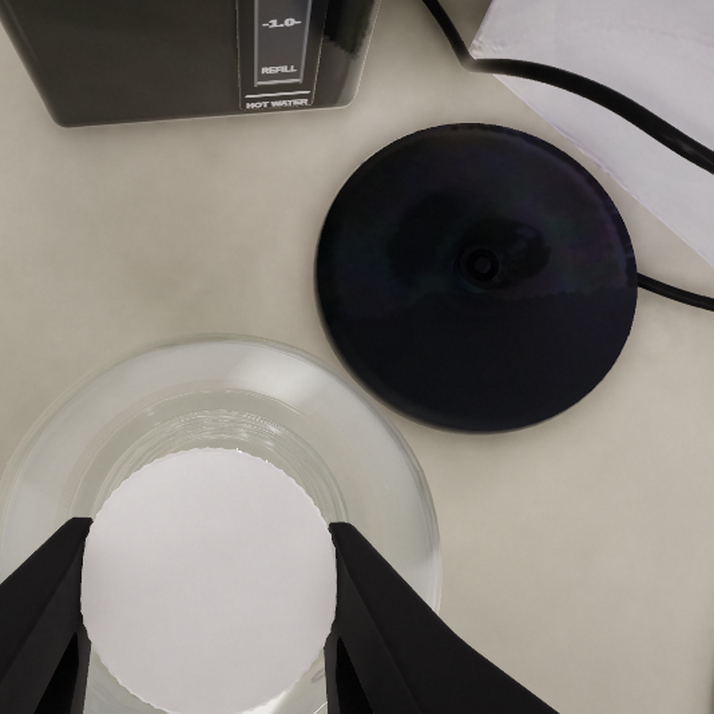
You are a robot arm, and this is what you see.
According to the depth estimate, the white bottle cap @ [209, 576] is 102 millimetres from the camera.
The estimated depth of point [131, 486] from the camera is 103 millimetres.
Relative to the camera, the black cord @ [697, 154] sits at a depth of 293 millimetres.
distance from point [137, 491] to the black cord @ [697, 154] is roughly 248 millimetres
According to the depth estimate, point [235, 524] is 104 millimetres from the camera.
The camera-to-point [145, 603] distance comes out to 100 millimetres.
